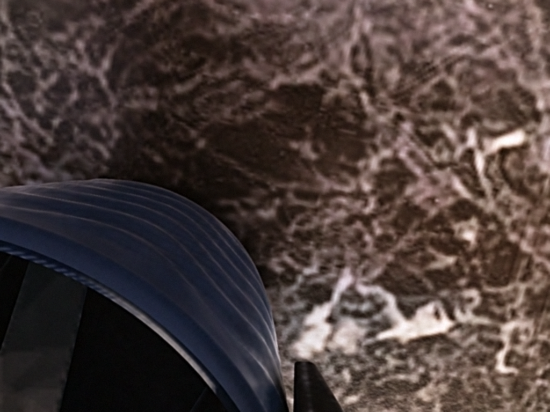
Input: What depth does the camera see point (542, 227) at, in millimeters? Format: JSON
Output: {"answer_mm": 141}
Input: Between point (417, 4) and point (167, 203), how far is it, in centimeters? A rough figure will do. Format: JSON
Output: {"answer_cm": 8}
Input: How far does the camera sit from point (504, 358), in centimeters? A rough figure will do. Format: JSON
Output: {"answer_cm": 15}
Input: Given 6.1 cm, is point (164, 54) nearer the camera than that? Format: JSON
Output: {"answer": false}
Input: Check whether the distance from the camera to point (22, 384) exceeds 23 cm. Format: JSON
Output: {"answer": false}
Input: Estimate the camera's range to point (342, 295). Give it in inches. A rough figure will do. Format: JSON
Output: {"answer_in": 6}
